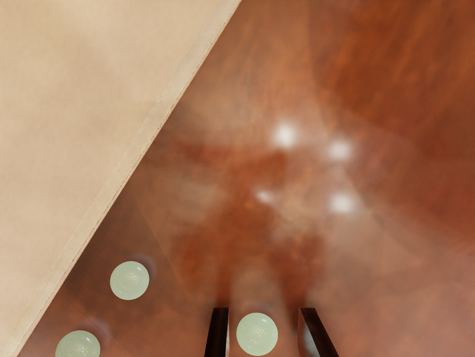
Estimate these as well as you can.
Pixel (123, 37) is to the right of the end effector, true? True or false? False.
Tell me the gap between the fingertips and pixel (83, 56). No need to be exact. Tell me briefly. About 6 inches from pixel (83, 56).
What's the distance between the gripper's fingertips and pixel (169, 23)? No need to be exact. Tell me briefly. Estimated at 5 inches.
